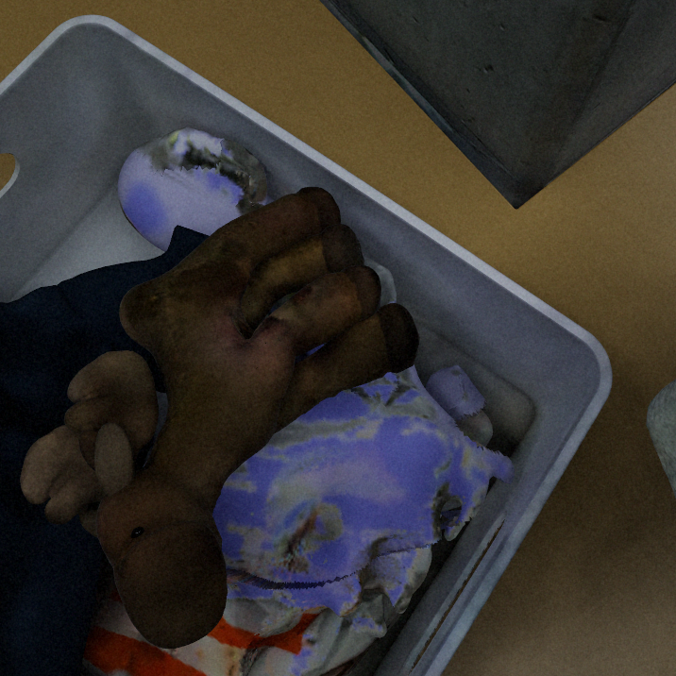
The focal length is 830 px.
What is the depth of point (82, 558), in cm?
39.4
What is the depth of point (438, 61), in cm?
62.7
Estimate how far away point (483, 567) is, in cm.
41.3
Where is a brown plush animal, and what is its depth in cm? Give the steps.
Location: (228, 369)
Opposite edges: (103, 549), (347, 225)
Apparent size = sqrt((347 - 103)^2 + (549 - 225)^2) = 406 px
Physical size ≈ 19.5 cm
Distance = focal length * physical size / apparent size = 830 * 19.5 / 406 = 39.9 cm
